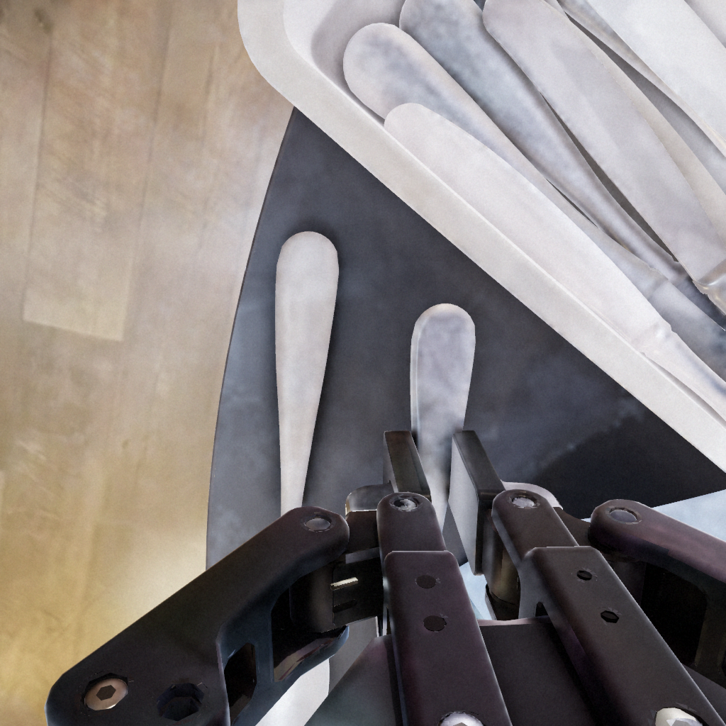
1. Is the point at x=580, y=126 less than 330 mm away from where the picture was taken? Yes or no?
yes
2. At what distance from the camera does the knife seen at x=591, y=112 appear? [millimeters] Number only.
168
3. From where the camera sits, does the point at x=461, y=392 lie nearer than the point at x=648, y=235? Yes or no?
yes
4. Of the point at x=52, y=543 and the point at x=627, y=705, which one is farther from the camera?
point at x=52, y=543
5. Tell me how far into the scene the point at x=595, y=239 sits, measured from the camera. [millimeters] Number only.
183
